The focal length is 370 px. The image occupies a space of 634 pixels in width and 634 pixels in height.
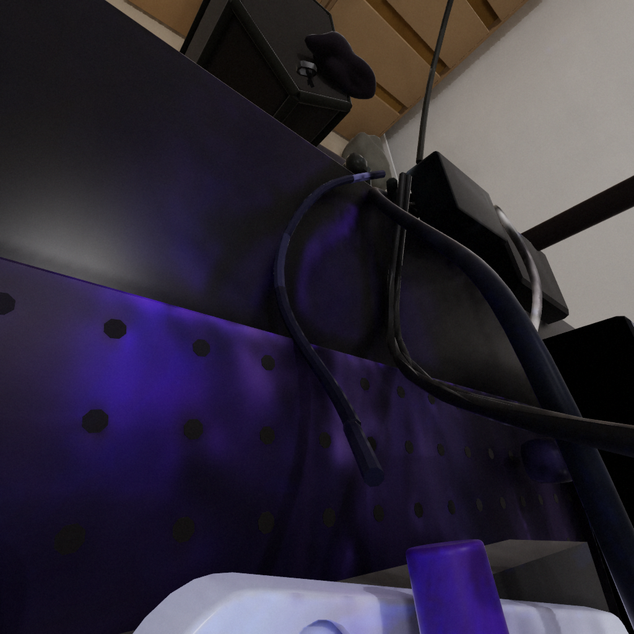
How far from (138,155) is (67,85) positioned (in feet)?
0.10

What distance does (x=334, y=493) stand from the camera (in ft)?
0.43

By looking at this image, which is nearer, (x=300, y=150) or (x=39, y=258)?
(x=39, y=258)

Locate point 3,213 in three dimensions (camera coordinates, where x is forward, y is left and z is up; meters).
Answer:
(0.106, 0.089, 0.029)

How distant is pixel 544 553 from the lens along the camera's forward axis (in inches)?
4.55

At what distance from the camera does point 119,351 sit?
10.1cm

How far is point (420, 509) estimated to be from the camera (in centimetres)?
15.5

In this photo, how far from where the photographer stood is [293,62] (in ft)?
3.19

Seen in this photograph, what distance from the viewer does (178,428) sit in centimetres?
10.3

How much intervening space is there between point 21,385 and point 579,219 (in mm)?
473

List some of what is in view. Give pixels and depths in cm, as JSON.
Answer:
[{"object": "dark lumpy cloth", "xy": [327, 57], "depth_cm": 100.0}]

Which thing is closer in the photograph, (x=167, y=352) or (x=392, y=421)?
(x=167, y=352)

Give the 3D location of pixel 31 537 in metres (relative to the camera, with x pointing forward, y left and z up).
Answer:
(0.076, 0.058, -0.045)

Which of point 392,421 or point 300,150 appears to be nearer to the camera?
point 392,421

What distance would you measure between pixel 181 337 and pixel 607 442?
0.10 m

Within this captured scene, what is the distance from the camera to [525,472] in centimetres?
22.9

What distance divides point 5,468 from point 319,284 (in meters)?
0.14

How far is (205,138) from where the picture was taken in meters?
0.17
